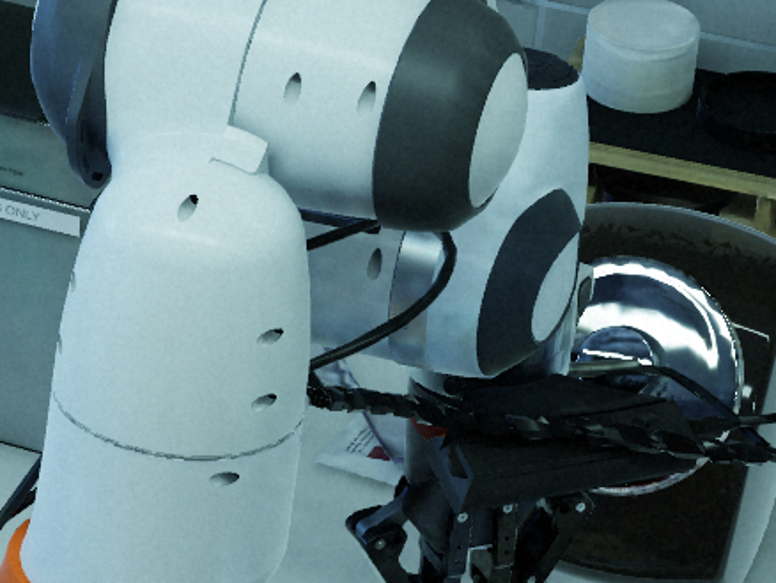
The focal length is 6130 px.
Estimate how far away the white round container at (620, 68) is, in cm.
344.8
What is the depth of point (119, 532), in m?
2.626
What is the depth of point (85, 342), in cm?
260.4
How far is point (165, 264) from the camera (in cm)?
257.0
